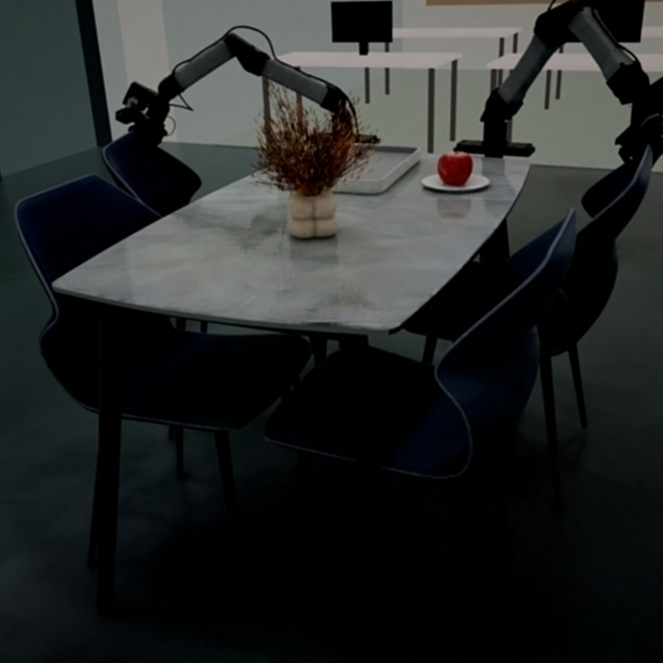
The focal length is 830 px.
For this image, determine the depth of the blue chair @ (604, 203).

About 1.96 m

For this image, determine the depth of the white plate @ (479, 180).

About 1.96 m

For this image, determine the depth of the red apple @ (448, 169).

About 1.90 m

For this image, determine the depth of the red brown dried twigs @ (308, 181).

About 1.54 m

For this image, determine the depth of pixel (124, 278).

About 1.44 m

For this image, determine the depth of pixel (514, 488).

About 2.07 m

